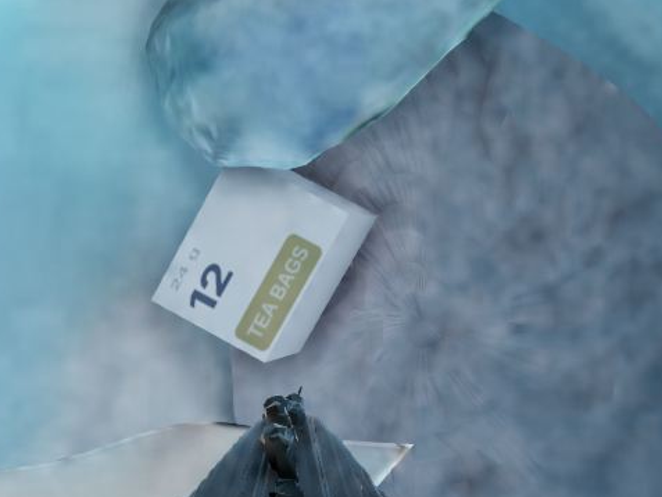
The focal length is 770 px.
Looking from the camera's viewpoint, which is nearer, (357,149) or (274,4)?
(274,4)

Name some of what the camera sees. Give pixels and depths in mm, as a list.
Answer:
- white printed carton (304, 235): 235 mm

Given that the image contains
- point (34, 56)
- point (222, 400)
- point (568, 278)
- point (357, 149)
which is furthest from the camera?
point (222, 400)

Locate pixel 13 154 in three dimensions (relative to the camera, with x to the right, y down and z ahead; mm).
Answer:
(-86, -25, 205)

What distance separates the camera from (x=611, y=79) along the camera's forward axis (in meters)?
0.288

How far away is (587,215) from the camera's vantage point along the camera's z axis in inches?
8.95

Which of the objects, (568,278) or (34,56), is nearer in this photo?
(34,56)

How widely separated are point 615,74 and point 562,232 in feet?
0.282

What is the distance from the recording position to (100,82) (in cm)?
24.1

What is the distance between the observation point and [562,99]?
0.231m

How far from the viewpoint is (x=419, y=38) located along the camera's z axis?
19.7 centimetres

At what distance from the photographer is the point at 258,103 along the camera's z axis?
21.5 centimetres

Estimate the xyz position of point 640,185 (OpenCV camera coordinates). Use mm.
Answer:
(88, -18, 224)

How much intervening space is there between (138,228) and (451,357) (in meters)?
0.116

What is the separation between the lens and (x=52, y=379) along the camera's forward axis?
0.222 metres

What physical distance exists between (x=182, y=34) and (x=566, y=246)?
0.429 ft

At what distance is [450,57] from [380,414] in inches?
4.60

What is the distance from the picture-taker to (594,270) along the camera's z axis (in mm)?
226
